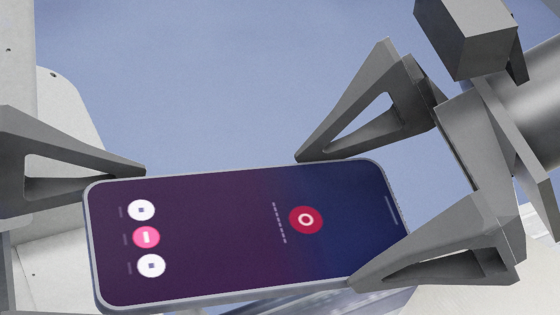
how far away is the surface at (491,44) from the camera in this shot Around 31 centimeters.
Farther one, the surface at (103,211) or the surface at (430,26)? The surface at (103,211).
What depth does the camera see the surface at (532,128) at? Around 36 centimeters.
